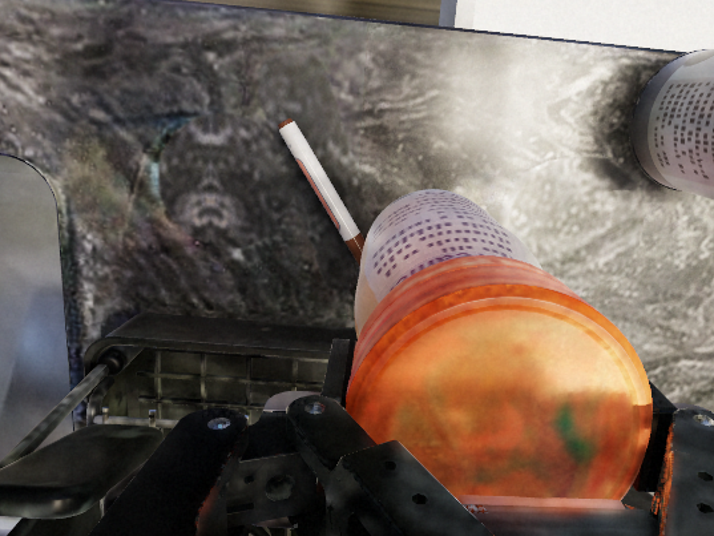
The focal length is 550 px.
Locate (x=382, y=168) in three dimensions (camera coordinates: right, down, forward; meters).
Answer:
(0.015, -0.058, 0.320)

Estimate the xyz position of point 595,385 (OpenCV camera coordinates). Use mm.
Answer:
(53, 26, 118)

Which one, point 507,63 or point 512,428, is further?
point 507,63

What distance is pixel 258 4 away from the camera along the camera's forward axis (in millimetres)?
1074

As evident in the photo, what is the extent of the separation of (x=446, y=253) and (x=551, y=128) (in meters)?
0.182

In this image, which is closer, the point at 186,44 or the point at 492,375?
the point at 492,375

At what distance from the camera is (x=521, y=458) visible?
12.4 cm

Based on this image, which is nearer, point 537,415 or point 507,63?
point 537,415

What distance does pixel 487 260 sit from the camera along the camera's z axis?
5.40 inches

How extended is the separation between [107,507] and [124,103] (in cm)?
21.6

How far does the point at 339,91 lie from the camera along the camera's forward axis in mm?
310

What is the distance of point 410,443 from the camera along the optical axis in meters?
0.124

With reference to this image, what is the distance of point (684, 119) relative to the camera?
250 mm

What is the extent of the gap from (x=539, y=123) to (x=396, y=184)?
0.290 feet

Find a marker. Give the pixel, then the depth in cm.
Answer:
(307, 158), 31.0 cm

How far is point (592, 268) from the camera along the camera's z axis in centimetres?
33.1

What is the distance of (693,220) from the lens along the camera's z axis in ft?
1.049

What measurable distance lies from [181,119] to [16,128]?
92 mm
